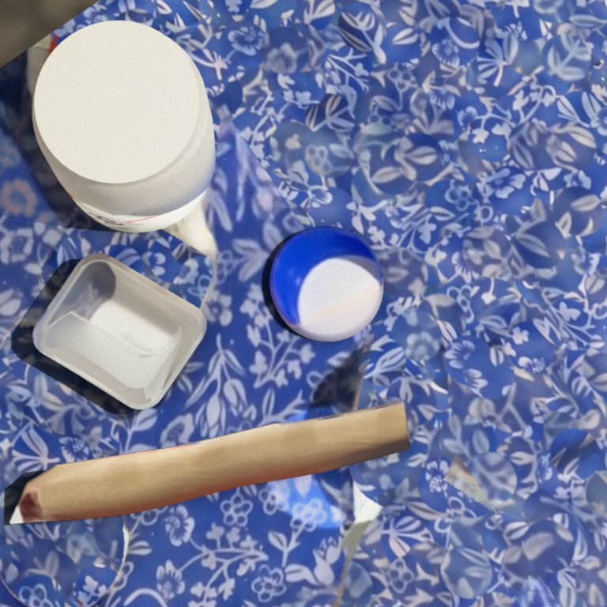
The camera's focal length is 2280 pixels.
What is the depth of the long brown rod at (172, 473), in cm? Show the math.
Physical size ≈ 24.3 cm
Edges: (17, 503), (408, 429)
Size in the image = √((408 − 17)² + (503 − 429)²) = 398 px
Distance from the camera = focal length × physical size ÷ size in the image = 2280 × 24.3 ÷ 398 = 139.2 cm
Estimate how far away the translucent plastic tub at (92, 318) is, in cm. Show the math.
Physical size ≈ 9.0 cm
Edges: (58, 292), (181, 368)
Size in the image = √((181 − 58)² + (368 − 292)²) = 145 px
Distance from the camera = focal length × physical size ÷ size in the image = 2280 × 9.0 ÷ 145 = 141.5 cm
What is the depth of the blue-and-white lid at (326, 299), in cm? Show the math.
Physical size ≈ 7.2 cm
Edges: (326, 226), (326, 341)
Size in the image = 341 − 226 = 115 px
Distance from the camera = focal length × physical size ÷ size in the image = 2280 × 7.2 ÷ 115 = 142.7 cm
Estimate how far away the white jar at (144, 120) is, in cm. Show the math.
Physical size ≈ 10.1 cm
Edges: (41, 150), (208, 103)
Size in the image = √((208 − 41)² + (150 − 103)²) = 173 px
Distance from the camera = focal length × physical size ÷ size in the image = 2280 × 10.1 ÷ 173 = 133.1 cm
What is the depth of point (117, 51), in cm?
131.8
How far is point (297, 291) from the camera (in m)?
1.423
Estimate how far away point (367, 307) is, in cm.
142.1
